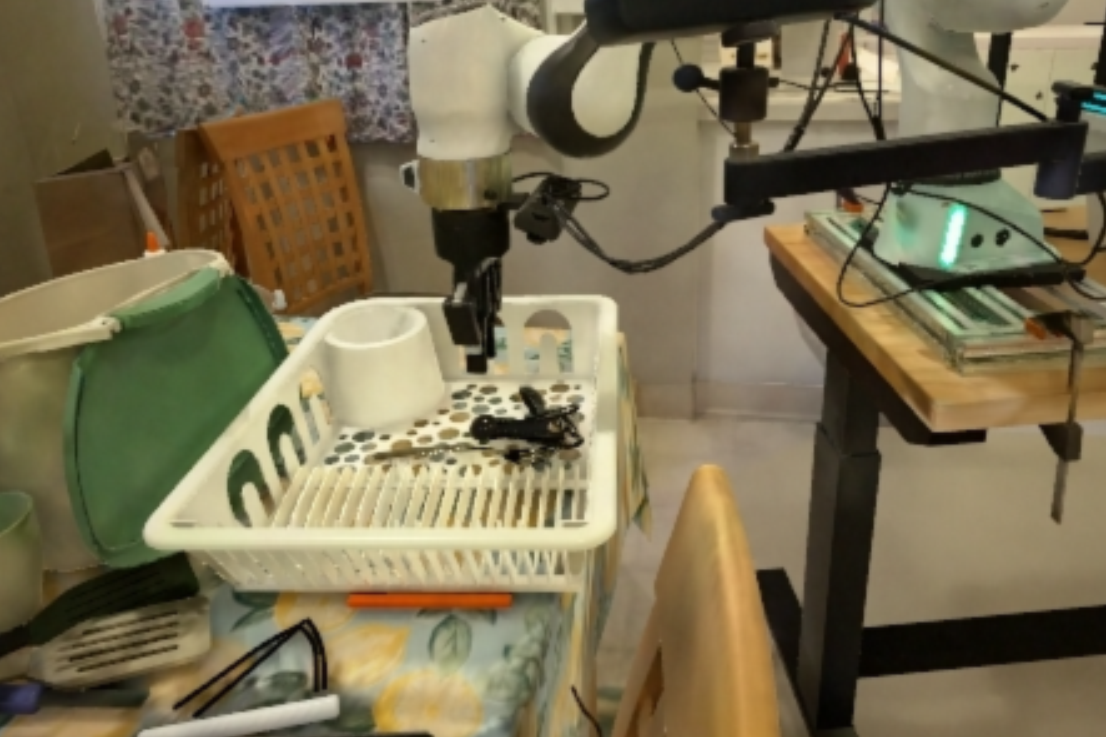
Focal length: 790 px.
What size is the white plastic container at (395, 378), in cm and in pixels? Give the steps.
Physical size ≈ 34.5 cm
Edge pixels: (215, 443), (616, 443)
Apparent size = 616 − 215 = 401 px
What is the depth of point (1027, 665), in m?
1.479
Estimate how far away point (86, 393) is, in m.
0.631
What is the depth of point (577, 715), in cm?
76.4
